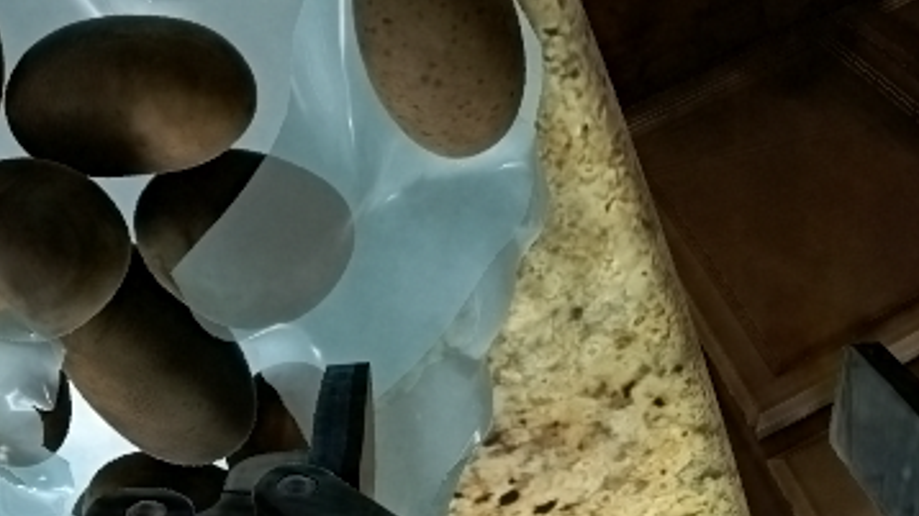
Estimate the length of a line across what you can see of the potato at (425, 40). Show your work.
True size ≈ 4.4 cm
Edges: (362, 62), (515, 11)
Size in pixels = √((515 - 362)² + (62 - 11)²) = 161 px
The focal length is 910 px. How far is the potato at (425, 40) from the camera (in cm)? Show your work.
Depth = focal length × true size / size in pixels = 910 × 4.4 / 161 = 24.9 cm
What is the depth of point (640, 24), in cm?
129.0
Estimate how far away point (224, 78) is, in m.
0.23
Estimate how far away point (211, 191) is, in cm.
24.8
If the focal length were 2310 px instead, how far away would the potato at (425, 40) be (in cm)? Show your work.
Depth = focal length × true size / size in pixels = 2310 × 4.4 / 161 = 63.1 cm
